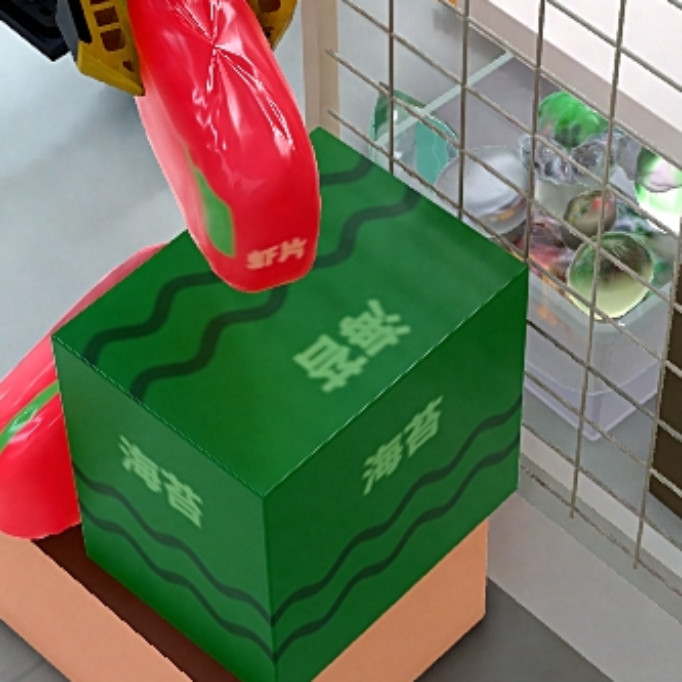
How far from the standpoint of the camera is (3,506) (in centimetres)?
141.5

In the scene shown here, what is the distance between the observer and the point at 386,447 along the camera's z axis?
4.329 ft

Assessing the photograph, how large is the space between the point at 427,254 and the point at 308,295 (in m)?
0.068

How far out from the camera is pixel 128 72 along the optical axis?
1.238 m

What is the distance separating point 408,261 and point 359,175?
0.220 feet

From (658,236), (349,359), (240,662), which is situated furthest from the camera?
(658,236)

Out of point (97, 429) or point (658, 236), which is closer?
point (97, 429)

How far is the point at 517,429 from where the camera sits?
143.9 centimetres

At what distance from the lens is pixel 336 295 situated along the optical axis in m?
1.324

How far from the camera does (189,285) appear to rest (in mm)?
1331

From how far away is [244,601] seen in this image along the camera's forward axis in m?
1.339

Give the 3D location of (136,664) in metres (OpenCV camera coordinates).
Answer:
(-0.116, 0.183, 1.465)

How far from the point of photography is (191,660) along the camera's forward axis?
1421mm

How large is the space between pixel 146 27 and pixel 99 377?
0.187 metres

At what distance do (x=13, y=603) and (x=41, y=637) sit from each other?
0.090ft

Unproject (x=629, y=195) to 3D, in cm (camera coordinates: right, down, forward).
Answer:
(17.7, -8.9, 155.6)

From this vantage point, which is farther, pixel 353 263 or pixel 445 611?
pixel 445 611
